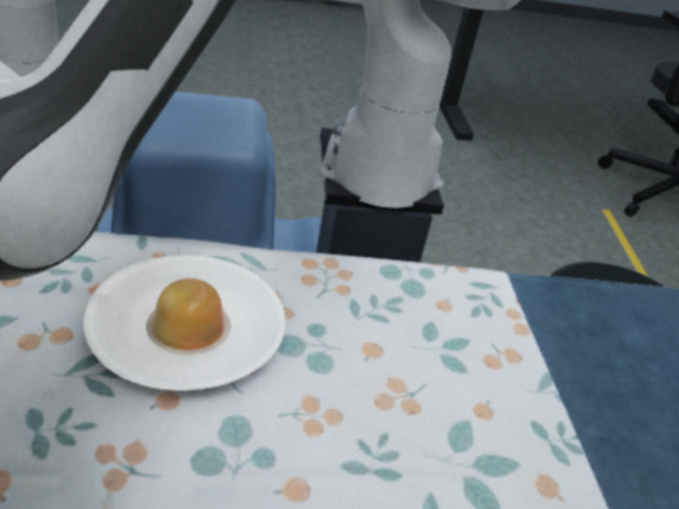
Between the spot at pixel <36, 235> and the amber jelly at <192, 308>, the lens is nearest to the spot at pixel <36, 235>.
In camera coordinates, the spot at pixel <117, 327> has a depth of seven hundred seventeen millimetres.
The depth of the white round plate at <131, 352> is six hundred ninety-three millimetres.
In the real scene, the amber jelly at <192, 308> and the white round plate at <131, 352> are separated by seventy-six millimetres, point to point.
Depth comparison of the spot at pixel <379, 196> and the spot at pixel <11, 134>: the farther is the spot at pixel <379, 196>.
The actual distance between the spot at pixel <258, 320> and the spot at pixel <36, 235> is close to four hundred twenty-eight millimetres.
Ranking the spot at pixel <258, 320> and the spot at pixel <381, 116> by depth, the farther comes out as the spot at pixel <381, 116>.
From the lens, the spot at pixel <91, 345> is about six hundred seventy-three millimetres away.
